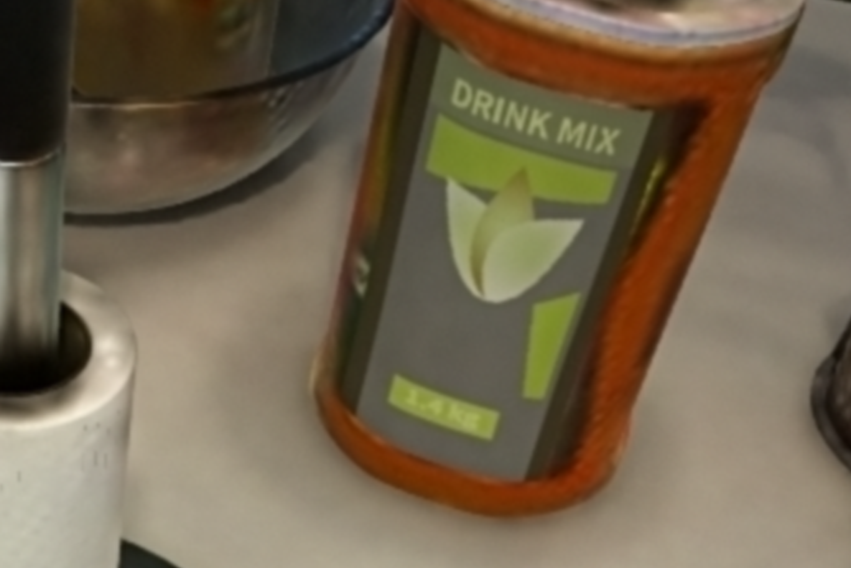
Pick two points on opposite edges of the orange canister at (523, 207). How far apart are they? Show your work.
Real size ≈ 12.3 cm
Edges: (359, 174), (700, 243)
Size in the image = √((700 - 359)² + (243 - 174)²) = 348 px
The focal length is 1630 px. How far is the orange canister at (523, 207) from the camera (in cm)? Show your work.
Distance from the camera = focal length · real size / size in the image = 1630 · 12.3 / 348 = 57.6 cm
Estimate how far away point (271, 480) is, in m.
0.647
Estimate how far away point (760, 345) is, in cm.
74.1
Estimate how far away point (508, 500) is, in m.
0.637
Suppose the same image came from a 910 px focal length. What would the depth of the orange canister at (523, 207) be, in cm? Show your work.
Distance from the camera = focal length · real size / size in the image = 910 · 12.3 / 348 = 32.2 cm
